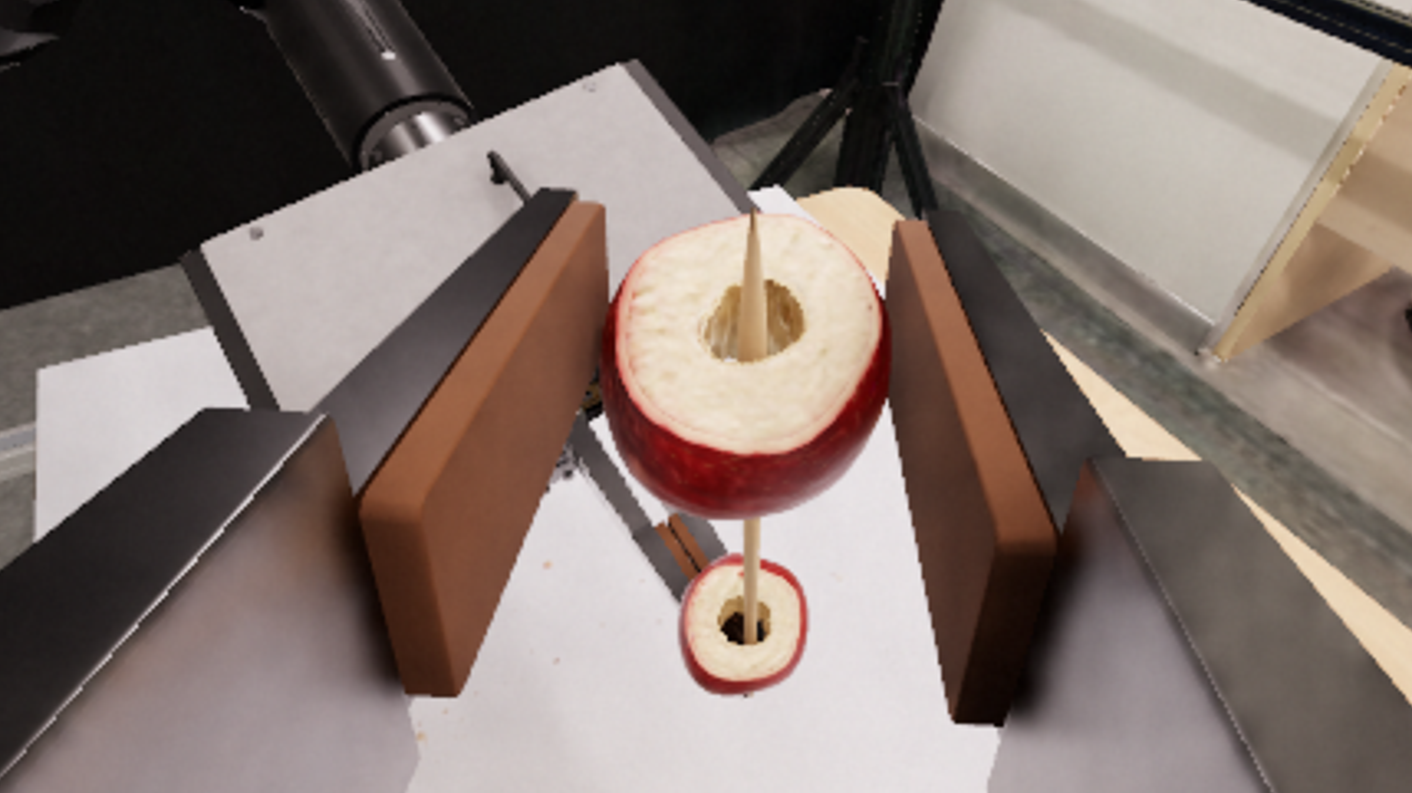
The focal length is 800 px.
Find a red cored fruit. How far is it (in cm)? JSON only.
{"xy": [653, 396], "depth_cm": 7.2}
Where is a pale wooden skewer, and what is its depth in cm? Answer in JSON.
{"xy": [755, 347], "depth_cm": 7.2}
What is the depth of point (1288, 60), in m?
1.23
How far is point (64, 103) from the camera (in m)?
1.20
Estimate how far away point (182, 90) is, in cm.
127.5
